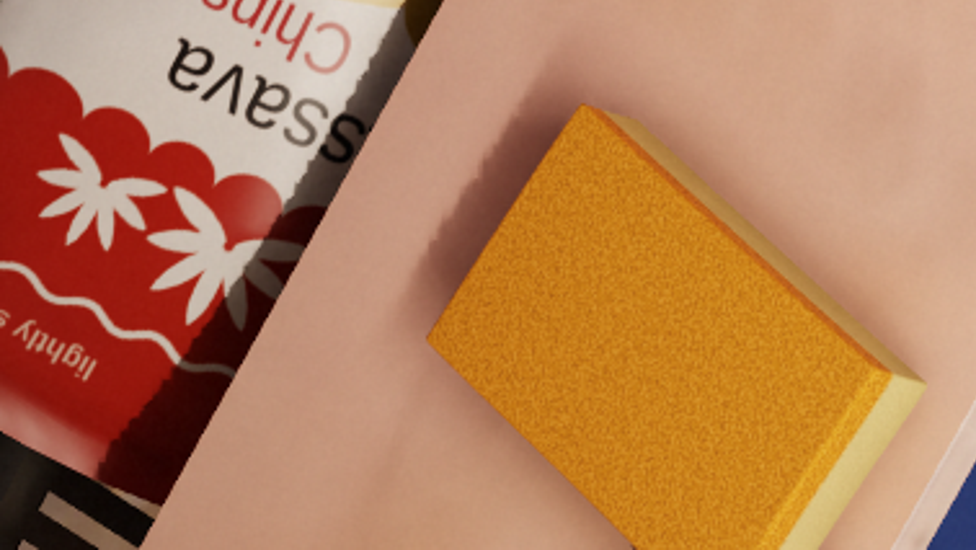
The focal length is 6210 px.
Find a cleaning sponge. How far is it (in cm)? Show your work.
Pixel: (775, 419)
Edge pixels: (562, 476), (773, 245)
Apparent span = √((773 - 562)² + (476 - 245)²) = 313 px
Actual span ≈ 7.2 cm
Distance from the camera = focal length · actual span / apparent span = 6210 · 7.2 / 313 = 142.8 cm
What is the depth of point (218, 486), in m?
1.51
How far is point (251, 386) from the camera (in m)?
1.51
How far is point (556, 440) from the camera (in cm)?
142.5
